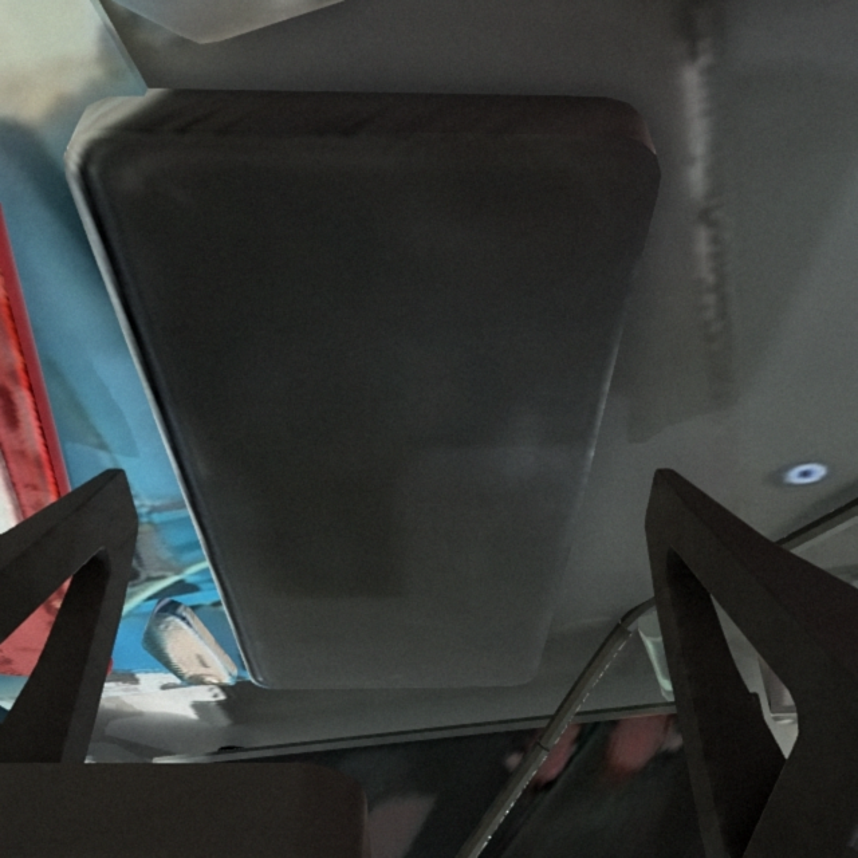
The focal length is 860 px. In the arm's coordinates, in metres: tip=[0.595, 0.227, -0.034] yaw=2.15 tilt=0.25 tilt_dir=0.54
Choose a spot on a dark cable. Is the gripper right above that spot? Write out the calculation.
Dark cable: at (602, 654)
Going straight down, the gripper lands at: (391, 480)
Offset right in the image ≈ 0.052 m
Offset up in the image ≈ -0.082 m
Image right, in the arm's axes = (cos(yaw), sin(yaw)) = (cos(2.15), sin(2.15)) = (-0.547, 0.837)
Image up, in the arm's axes = (-sin(yaw), cos(yaw)) = (-0.837, -0.547)
Move = offset right × image right + offset up × image up = 0.052 × (-0.547, 0.837) + (-0.082) × (-0.837, -0.547) = (0.040, 0.088) m
New position = tip + move = (0.595, 0.227) + (0.040, 0.088) = (0.635, 0.315) m
Distance to move = √(0.040² + 0.088²) = 0.097 m
Lined up (within 0.02 m)? 0.097 ≥ 0.02, so no
